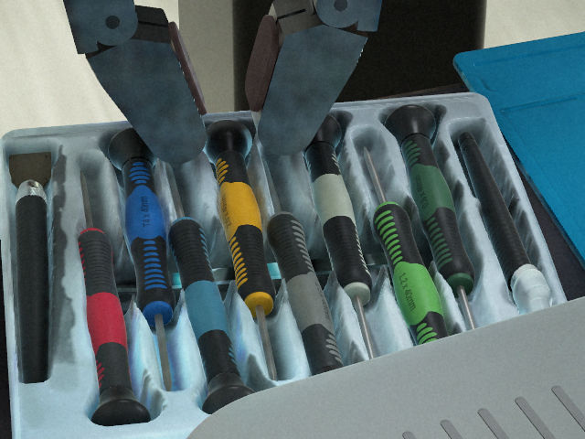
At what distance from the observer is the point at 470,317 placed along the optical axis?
0.75 m

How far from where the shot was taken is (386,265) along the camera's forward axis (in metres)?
0.79

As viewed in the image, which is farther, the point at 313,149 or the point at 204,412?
the point at 313,149

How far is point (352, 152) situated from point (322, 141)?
1.3 centimetres

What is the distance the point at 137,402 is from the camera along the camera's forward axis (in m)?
0.70

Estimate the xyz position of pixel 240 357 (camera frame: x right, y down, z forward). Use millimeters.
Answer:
(-17, 45, 736)

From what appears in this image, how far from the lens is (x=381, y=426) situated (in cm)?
37.1

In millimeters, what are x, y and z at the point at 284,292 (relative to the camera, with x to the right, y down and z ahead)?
(-3, 24, 754)

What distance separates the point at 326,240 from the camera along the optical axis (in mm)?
781

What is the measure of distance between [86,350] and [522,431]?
0.37 meters

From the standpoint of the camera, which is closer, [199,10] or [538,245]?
[538,245]

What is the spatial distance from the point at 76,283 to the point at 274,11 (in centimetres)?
12.6

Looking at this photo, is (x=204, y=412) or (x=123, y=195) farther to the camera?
(x=123, y=195)

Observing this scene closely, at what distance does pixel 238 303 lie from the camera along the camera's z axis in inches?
29.44

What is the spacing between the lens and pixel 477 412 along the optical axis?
1.227ft

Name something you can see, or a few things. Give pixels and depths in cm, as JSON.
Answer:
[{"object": "dark green screwdriver", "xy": [452, 262], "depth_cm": 76.3}, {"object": "red screwdriver", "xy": [116, 401], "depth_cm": 70.3}, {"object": "light green screwdriver", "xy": [398, 256], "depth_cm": 76.9}]

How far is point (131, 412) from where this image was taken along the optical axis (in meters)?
0.70

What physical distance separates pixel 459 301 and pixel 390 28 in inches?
17.19
